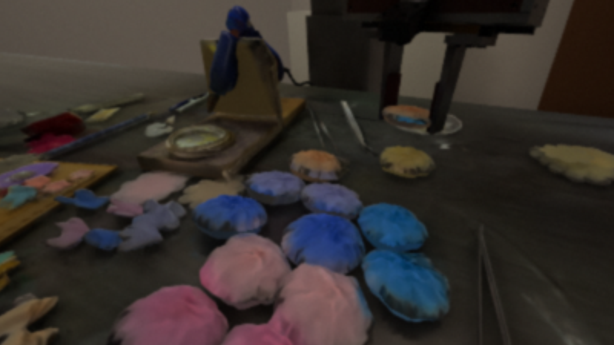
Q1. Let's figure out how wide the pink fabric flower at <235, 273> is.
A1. 4.2 cm.

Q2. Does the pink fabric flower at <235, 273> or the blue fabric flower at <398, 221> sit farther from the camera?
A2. The blue fabric flower.

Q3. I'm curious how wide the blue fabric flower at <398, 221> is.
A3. 4.3 cm.

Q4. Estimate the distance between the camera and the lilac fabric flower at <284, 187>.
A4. 22.1 cm.

